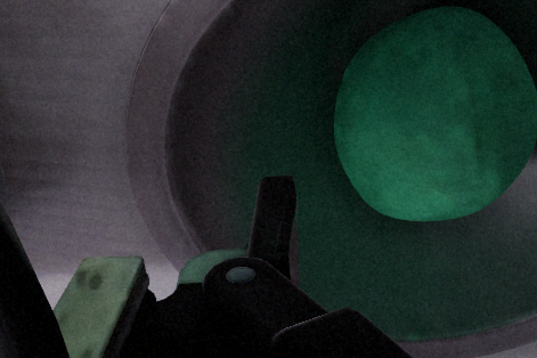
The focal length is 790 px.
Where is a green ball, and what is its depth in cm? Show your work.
Location: (445, 110)
Edges: (341, 164), (528, 70)
Apparent size = √((528 − 341)² + (164 − 70)²) = 209 px
Actual size ≈ 6.2 cm
Depth = focal length × actual size ÷ apparent size = 790 × 6.2 ÷ 209 = 23.4 cm
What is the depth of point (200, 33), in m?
0.199
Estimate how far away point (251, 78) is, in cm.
26.3
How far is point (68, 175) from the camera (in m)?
0.230
